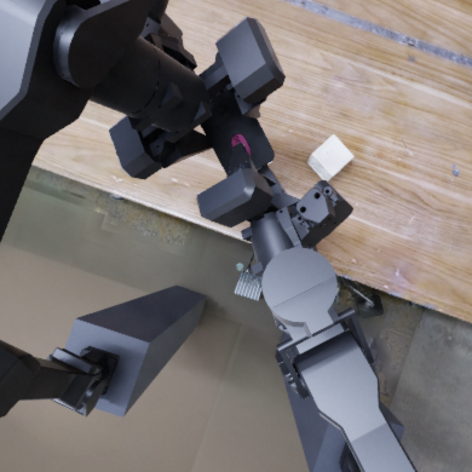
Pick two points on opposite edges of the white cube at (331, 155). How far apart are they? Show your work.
Actual span ≈ 7.0 cm
Edges: (315, 171), (344, 145)
Span in the image = √((344 − 315)² + (171 − 145)²) = 39 px
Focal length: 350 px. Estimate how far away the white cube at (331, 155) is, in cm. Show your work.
Distance from the camera = focal length × actual span / span in the image = 350 × 7.0 / 39 = 62.8 cm
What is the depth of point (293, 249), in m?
0.269
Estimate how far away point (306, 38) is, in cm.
66.3
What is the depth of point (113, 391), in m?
0.625
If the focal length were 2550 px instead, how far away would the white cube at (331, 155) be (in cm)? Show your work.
Distance from the camera = focal length × actual span / span in the image = 2550 × 7.0 / 39 = 457.7 cm
